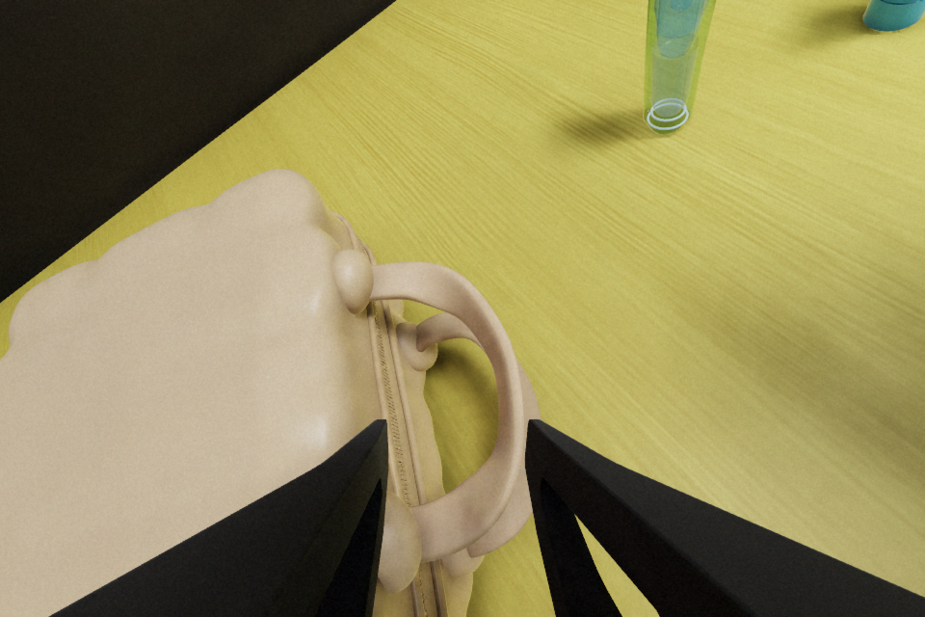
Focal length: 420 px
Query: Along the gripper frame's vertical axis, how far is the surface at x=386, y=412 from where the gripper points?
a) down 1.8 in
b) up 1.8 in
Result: a)
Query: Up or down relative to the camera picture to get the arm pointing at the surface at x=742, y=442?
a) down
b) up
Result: a)
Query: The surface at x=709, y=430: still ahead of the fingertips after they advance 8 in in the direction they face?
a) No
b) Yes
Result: a)
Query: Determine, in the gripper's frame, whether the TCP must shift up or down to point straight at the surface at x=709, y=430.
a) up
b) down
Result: b)
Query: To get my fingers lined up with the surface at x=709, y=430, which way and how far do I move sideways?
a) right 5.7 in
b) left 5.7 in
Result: a)
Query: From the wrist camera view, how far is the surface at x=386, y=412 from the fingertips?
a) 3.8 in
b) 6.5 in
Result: a)
